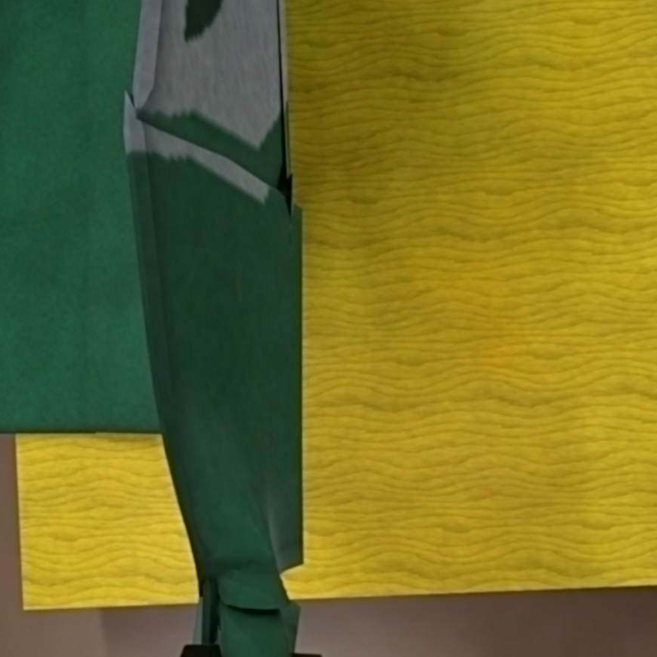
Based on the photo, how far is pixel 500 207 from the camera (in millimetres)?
455

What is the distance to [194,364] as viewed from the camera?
17.1cm

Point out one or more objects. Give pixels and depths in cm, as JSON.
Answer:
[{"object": "polo shirt", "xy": [163, 87], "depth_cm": 16.6}]

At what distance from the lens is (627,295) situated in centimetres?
44.7

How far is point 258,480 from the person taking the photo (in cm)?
17.8

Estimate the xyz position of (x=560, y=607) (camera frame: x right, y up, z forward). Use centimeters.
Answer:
(12.5, -15.0, 51.0)

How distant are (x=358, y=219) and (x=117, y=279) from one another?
0.400 feet

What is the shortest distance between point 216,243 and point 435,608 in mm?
382

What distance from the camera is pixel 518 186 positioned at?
1.493 ft

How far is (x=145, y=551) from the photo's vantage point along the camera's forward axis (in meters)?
0.461

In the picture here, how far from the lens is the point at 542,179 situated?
0.454 m

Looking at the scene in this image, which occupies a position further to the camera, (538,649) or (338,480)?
(538,649)

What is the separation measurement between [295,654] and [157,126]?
3.67 inches

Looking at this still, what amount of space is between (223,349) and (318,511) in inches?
11.20

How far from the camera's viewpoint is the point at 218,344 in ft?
0.593

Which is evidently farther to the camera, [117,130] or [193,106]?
[117,130]

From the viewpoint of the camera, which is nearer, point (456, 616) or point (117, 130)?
point (117, 130)

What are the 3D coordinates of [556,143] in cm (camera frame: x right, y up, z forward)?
(10.9, 8.9, 45.5)
